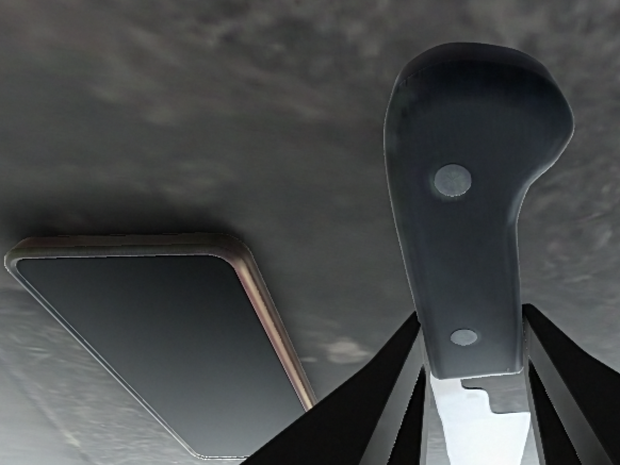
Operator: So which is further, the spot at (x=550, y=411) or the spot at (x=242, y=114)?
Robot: spot at (x=242, y=114)
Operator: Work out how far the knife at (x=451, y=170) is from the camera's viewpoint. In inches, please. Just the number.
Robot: 2.6
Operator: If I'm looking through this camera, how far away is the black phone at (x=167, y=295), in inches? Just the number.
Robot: 7.6
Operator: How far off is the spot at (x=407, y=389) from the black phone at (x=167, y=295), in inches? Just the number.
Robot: 5.3
